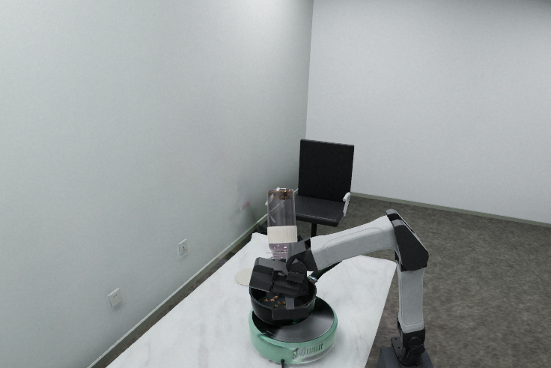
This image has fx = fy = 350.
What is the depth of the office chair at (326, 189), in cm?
293.5
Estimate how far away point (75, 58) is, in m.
1.16
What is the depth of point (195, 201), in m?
2.30
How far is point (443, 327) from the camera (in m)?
2.08
